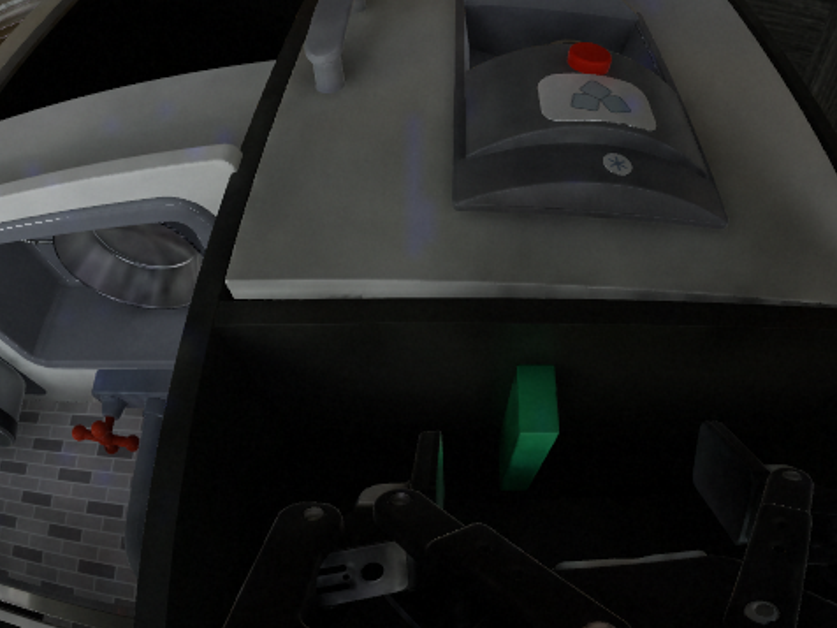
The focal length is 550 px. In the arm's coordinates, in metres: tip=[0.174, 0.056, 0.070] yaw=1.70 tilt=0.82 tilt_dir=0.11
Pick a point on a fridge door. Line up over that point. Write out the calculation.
Fridge door: at (674, 146)
Where the gripper would land: (560, 333)
Error right in the image ~ 0.048 m
Error up in the image ~ 0.027 m
Image right, in the arm's axes = (cos(yaw), sin(yaw)) = (cos(1.70), sin(1.70)) = (-0.129, 0.992)
Image up, in the arm's axes = (-sin(yaw), cos(yaw)) = (-0.992, -0.129)
Move = error right * image right + error up * image up = 0.048 * (-0.129, 0.992) + 0.027 * (-0.992, -0.129) = (-0.033, 0.044) m
Goal = tip + move = (0.174, 0.056) + (-0.033, 0.044) = (0.141, 0.100) m
Length of the move = sqrt((-0.033)**2 + 0.044**2) = 0.055 m
Lined up before moving (within 0.02 m)? 0.055 >= 0.02, so no
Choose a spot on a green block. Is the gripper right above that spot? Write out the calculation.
Green block: at (537, 394)
Where the gripper would land: (560, 333)
Error right in the image ~ -0.007 m
Error up in the image ~ -0.022 m
Image right, in the arm's axes = (cos(yaw), sin(yaw)) = (cos(1.70), sin(1.70)) = (-0.129, 0.992)
Image up, in the arm's axes = (-sin(yaw), cos(yaw)) = (-0.992, -0.129)
Move = error right * image right + error up * image up = -0.007 * (-0.129, 0.992) + (-0.022) * (-0.992, -0.129) = (0.023, -0.004) m
Goal = tip + move = (0.174, 0.056) + (0.023, -0.004) = (0.197, 0.052) m
Length of the move = sqrt(0.023**2 + (-0.004)**2) = 0.023 m
Lined up (within 0.02 m)? 0.023 >= 0.02, so no
